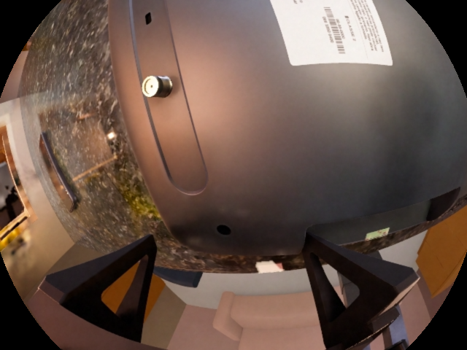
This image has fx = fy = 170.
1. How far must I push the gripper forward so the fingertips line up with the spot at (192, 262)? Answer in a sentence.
Only counting the approach direction, the spot at (192, 262) is forward of the fingertip plane by 60 millimeters.
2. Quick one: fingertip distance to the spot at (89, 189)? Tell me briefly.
Distance from the fingertips to the spot at (89, 189): 230 millimeters.
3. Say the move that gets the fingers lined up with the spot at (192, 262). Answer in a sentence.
To line the gripper up with the spot at (192, 262), it should move 47 millimeters to the left and 92 millimeters down.
